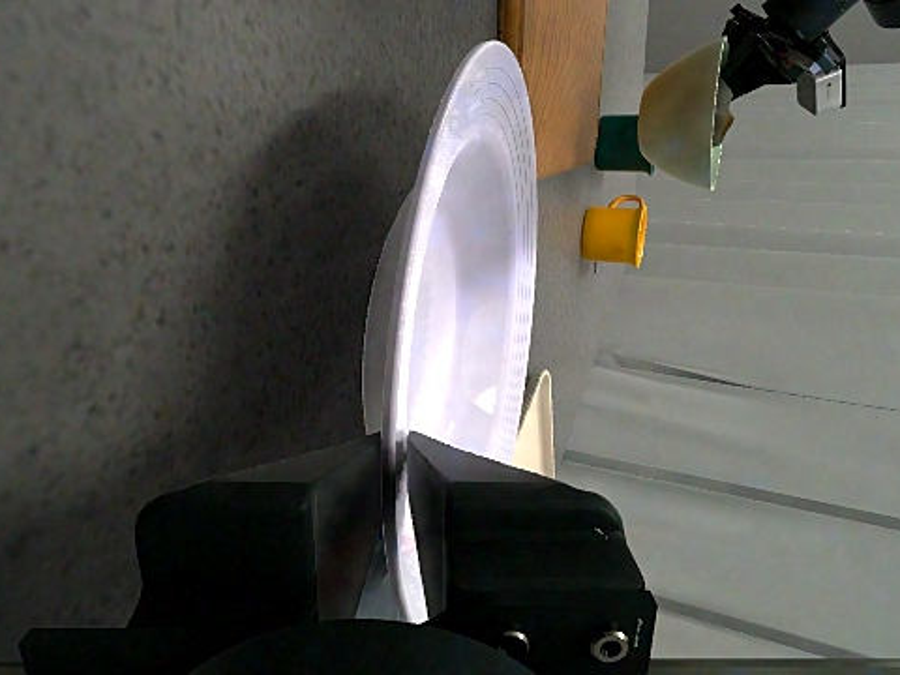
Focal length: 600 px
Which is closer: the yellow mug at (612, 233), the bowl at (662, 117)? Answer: bowl
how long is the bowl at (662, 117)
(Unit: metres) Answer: 0.107
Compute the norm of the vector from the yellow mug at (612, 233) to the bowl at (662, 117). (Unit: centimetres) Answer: 22.1
